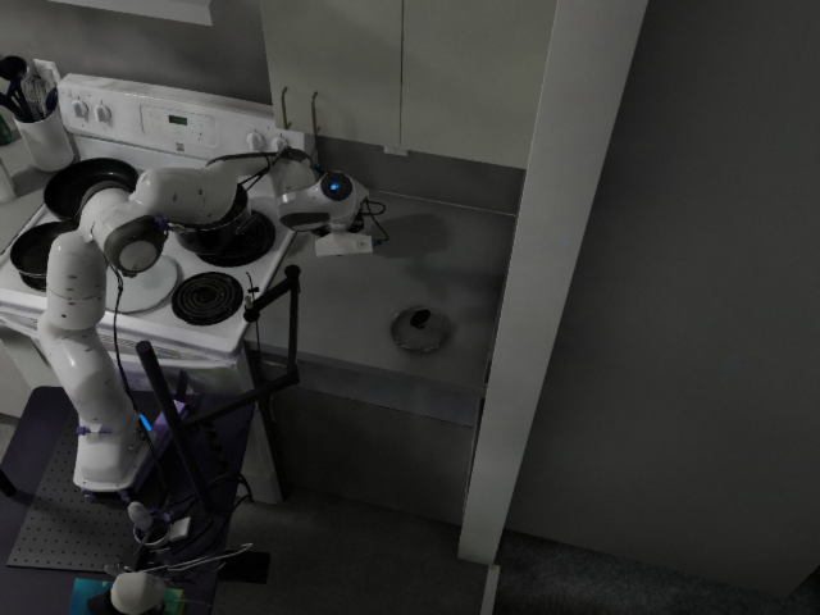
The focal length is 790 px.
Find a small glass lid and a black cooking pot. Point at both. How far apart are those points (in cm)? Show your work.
Small glass lid: pixel (410, 336), depth ≈ 200.0 cm
Black cooking pot: pixel (223, 244), depth ≈ 215.8 cm
Difference in the image plane ≈ 56.8 cm
Depth difference = 215.8 − 200.0 = 15.8 cm
Total distance = √(difference in the image plane² + depth difference²) = √(56.8² + 15.8²) = 59.0 cm
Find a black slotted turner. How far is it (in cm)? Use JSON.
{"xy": [28, 118], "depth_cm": 228.5}
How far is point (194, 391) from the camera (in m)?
2.152
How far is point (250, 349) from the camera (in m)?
2.040
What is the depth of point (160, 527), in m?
1.818
